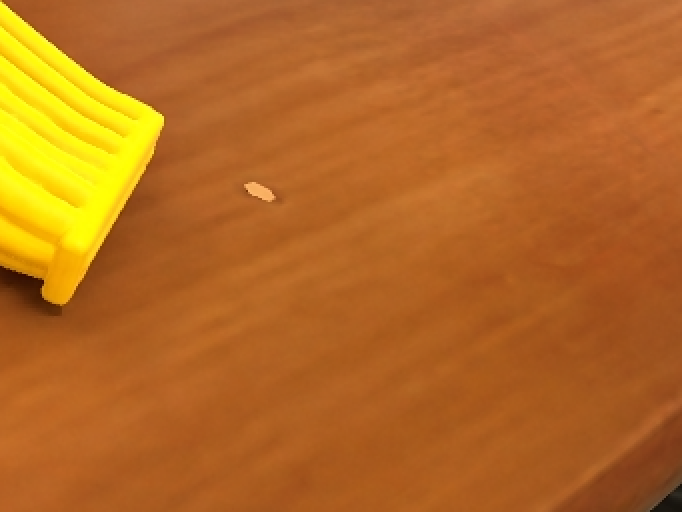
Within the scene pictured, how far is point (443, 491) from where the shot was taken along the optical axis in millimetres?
198

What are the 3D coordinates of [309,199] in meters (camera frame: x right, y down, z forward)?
(-0.006, -0.010, 0.234)

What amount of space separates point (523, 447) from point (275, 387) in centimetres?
4.1

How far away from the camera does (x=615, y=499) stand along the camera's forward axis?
0.710 feet

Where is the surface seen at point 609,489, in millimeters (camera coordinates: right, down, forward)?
(42, 37, 215)

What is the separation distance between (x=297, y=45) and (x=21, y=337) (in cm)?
10.5

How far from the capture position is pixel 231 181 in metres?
0.228

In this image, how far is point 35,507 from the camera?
16.7cm

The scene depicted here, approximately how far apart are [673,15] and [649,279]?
0.114 m

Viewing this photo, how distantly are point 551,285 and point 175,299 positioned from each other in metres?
0.075

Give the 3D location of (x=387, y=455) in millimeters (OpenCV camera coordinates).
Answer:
(7, 29, 198)

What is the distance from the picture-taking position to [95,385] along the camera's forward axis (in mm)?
185

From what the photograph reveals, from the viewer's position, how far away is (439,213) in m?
0.246

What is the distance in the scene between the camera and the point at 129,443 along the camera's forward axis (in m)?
0.180

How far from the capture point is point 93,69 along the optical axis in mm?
235

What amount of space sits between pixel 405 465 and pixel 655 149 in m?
0.125

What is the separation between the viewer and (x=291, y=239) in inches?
8.82

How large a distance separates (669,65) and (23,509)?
21.4 centimetres
